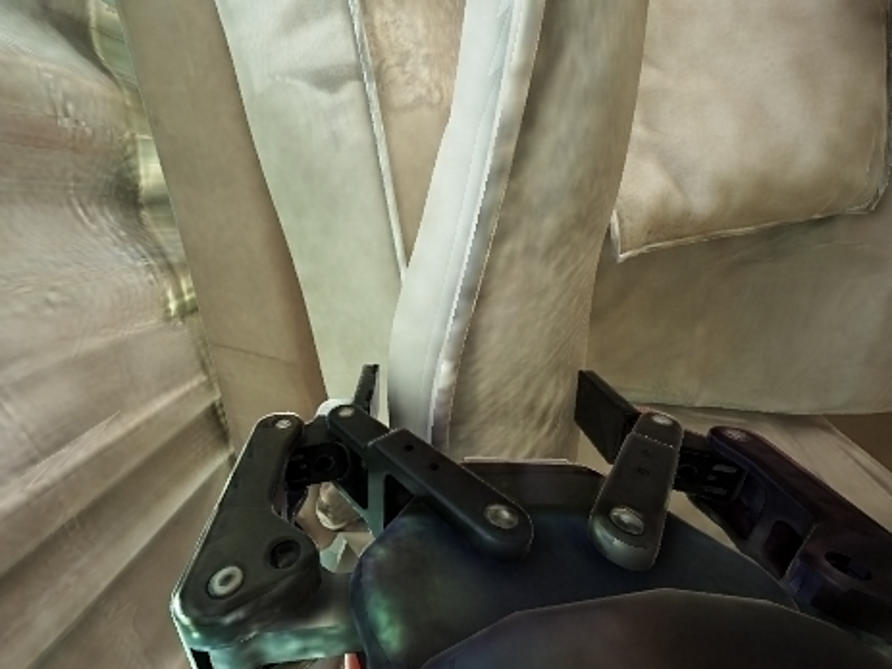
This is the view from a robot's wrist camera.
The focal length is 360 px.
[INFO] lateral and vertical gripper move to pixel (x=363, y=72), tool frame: 5.8 cm to the left, 15.5 cm up
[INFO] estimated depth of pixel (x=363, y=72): 23.3 cm
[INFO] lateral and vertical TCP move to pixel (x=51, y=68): 31.3 cm to the left, 17.6 cm up
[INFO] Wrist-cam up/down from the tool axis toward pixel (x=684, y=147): up
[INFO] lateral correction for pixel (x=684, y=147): right
